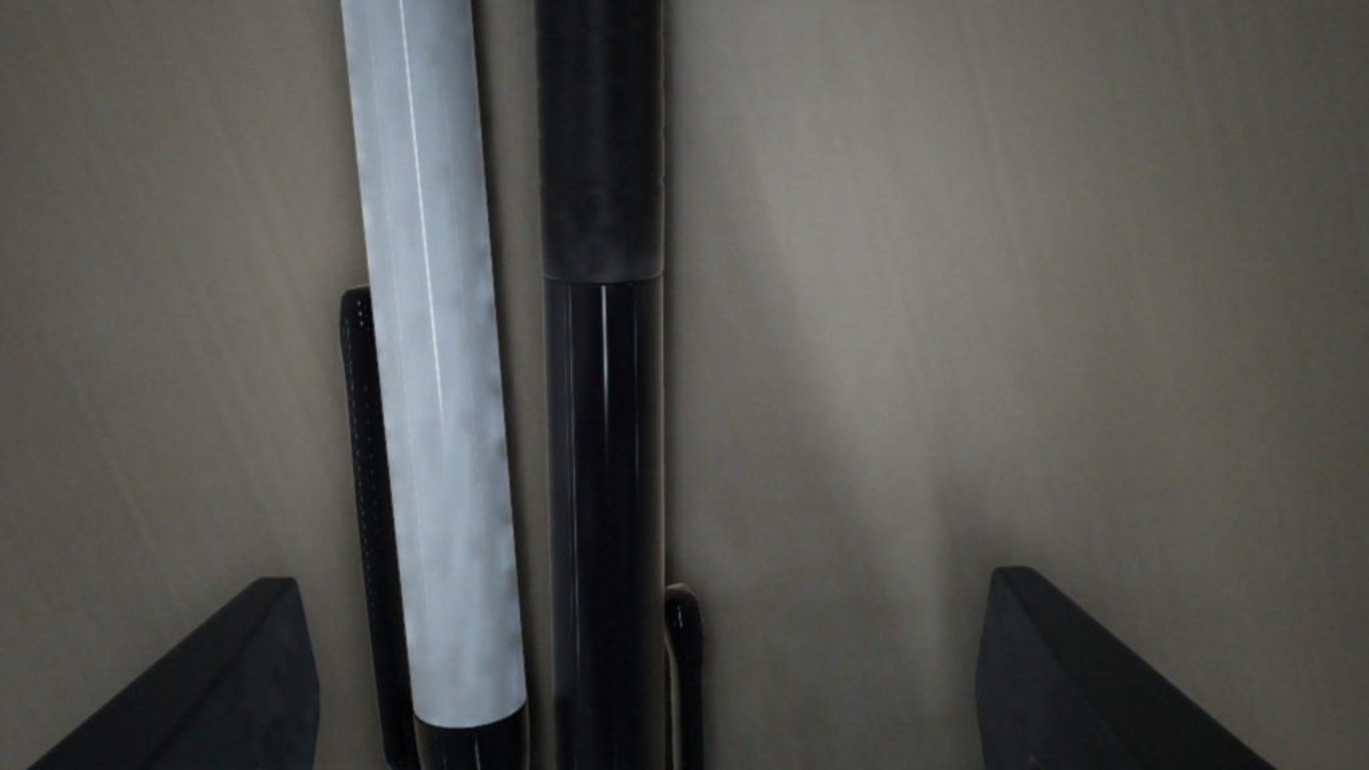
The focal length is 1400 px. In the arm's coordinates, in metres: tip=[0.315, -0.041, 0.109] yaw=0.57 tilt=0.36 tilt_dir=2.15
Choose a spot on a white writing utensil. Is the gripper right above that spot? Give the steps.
White writing utensil: pixel (447, 607)
Going straight down, the gripper lands at: (648, 565)
Offset right in the image ≈ -0.017 m
Offset up in the image ≈ -0.003 m
Image right, in the arm's axes = (cos(yaw), sin(yaw)) = (cos(0.57), sin(0.57)) = (0.842, 0.540)
Image up, in the arm's axes = (-sin(yaw), cos(yaw)) = (-0.540, 0.842)
Move = offset right × image right + offset up × image up = -0.017 × (0.842, 0.540) + (-0.003) × (-0.540, 0.842) = (-0.013, -0.012) m
New position = tip + move = (0.315, -0.041) + (-0.013, -0.012) = (0.302, -0.053) m
Length of the move = √((-0.013)² + (-0.012)²) = 0.018 m
Lined up (within 0.02 m)? 0.018 < 0.02, so yes
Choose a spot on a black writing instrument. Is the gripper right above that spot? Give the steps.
Black writing instrument: pixel (592, 324)
Going straight down, the gripper lands at: (648, 565)
Offset right in the image ≈ -0.004 m
Offset up in the image ≈ 0.023 m
Image right, in the arm's axes = (cos(yaw), sin(yaw)) = (cos(0.57), sin(0.57)) = (0.842, 0.540)
Image up, in the arm's axes = (-sin(yaw), cos(yaw)) = (-0.540, 0.842)
Move = offset right × image right + offset up × image up = -0.004 × (0.842, 0.540) + 0.023 × (-0.540, 0.842) = (-0.016, 0.017) m
New position = tip + move = (0.315, -0.041) + (-0.016, 0.017) = (0.299, -0.024) m
Length of the move = √((-0.016)² + 0.017²) = 0.023 m
Lined up (within 0.02 m)? 0.023 ≥ 0.02, so no
